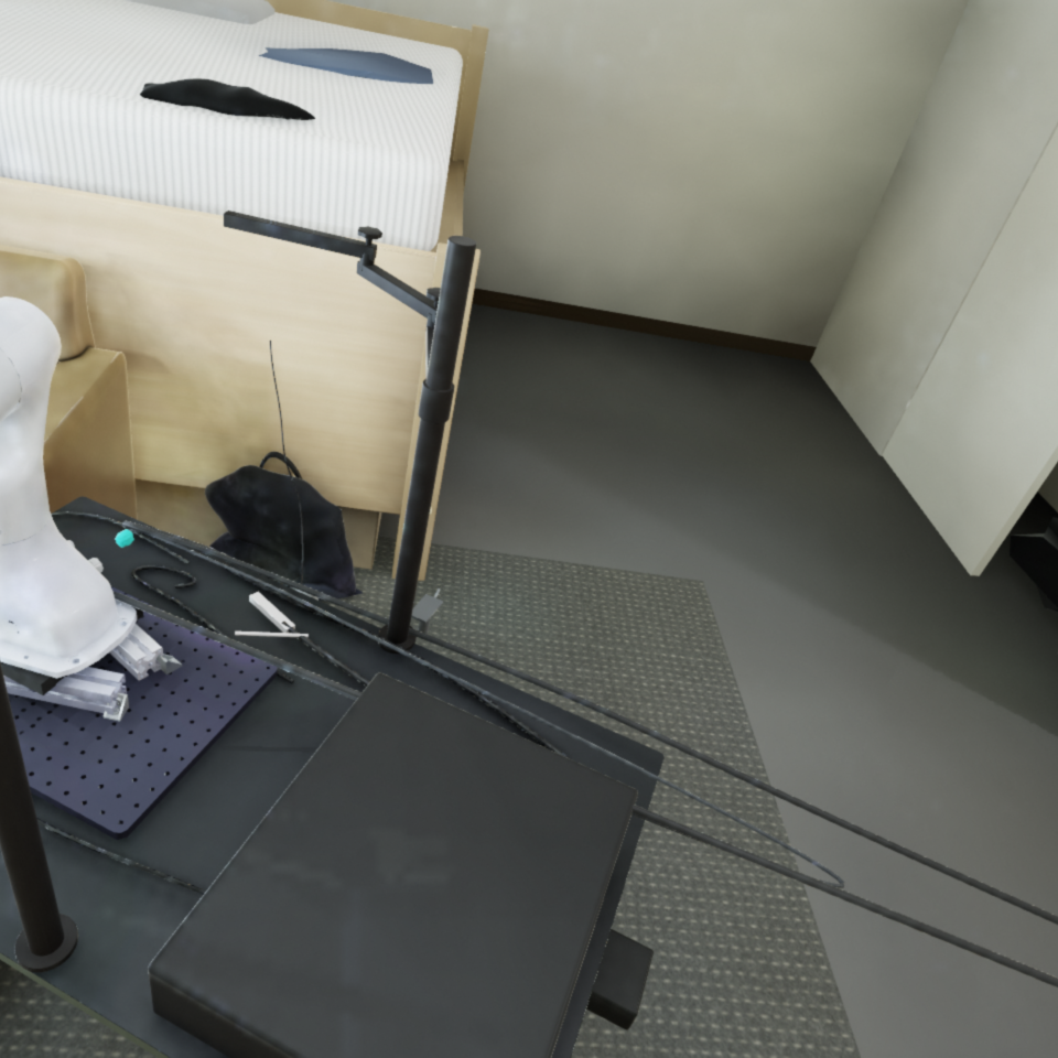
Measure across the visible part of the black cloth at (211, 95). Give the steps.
Actual size ≈ 37.8 cm
Edges: (146, 83), (312, 114)
Size in the image = √((312 − 146)² + (114 − 83)²) = 169 px
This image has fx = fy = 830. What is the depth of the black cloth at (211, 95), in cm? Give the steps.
Depth = focal length × actual size ÷ size in the image = 830 × 37.8 ÷ 169 = 185.6 cm
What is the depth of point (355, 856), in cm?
86.7
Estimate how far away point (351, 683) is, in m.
1.17
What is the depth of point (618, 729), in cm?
217.0
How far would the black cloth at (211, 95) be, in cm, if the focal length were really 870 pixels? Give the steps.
Depth = focal length × actual size ÷ size in the image = 870 × 37.8 ÷ 169 = 194.6 cm
